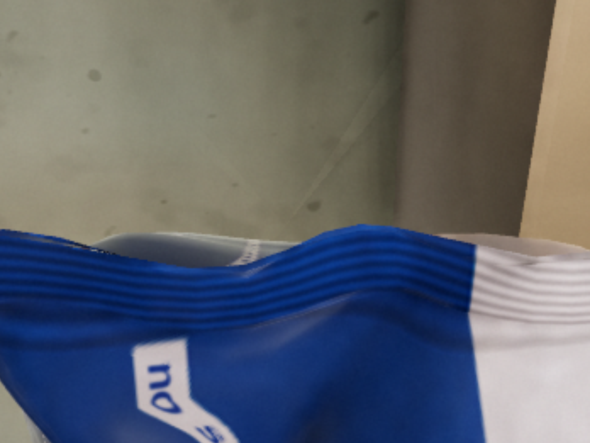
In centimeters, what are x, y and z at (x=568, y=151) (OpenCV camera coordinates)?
(4.0, -1.0, 18.5)

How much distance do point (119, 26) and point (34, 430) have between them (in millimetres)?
158

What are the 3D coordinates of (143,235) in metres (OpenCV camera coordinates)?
(-0.017, 0.002, 0.146)

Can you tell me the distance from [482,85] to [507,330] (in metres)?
0.097

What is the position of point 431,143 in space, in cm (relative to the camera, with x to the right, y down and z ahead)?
(2.9, -1.6, 26.8)

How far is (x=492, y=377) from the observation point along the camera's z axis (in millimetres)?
123

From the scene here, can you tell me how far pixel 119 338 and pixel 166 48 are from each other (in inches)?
6.98

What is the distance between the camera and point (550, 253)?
145mm

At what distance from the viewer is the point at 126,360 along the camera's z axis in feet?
0.409

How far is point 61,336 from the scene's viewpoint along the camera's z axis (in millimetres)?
124

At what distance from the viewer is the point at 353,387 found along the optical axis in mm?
125

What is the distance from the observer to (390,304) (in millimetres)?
127

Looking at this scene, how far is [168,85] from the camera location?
0.987 feet

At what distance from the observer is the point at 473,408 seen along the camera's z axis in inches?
4.81

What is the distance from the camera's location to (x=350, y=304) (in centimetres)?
12.7

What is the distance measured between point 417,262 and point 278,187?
203mm

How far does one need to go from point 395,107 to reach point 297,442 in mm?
193
